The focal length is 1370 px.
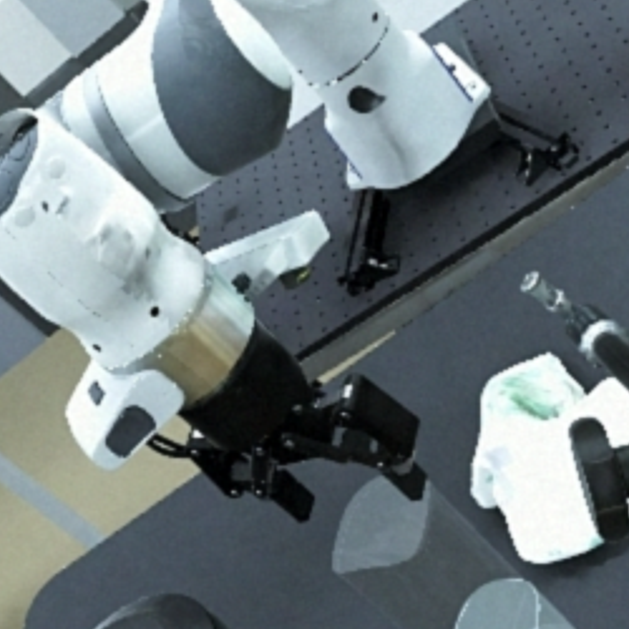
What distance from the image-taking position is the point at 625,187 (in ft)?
4.41

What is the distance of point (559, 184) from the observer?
4.600 ft

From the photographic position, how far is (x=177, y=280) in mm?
757

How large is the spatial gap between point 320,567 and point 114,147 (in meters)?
0.60

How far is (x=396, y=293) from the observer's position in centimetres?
146.0

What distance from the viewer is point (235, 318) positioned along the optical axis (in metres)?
0.78

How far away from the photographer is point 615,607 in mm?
1032

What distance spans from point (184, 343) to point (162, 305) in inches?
1.03

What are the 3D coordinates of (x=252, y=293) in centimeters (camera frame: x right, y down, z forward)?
(-3.7, -1.3, 82.9)

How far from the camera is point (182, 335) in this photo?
759 millimetres

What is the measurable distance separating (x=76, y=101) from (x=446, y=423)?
1.980ft

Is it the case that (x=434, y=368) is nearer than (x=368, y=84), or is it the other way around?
(x=434, y=368)

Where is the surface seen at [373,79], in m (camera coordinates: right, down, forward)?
(0.061, -0.243, 1.433)

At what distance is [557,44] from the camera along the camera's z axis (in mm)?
1578

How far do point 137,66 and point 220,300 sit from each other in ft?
0.46

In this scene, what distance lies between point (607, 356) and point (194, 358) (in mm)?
286

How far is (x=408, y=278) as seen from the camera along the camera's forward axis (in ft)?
4.78

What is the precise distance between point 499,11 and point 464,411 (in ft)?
2.10

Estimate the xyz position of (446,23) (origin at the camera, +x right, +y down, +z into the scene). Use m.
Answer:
(0.158, -0.349, 1.670)
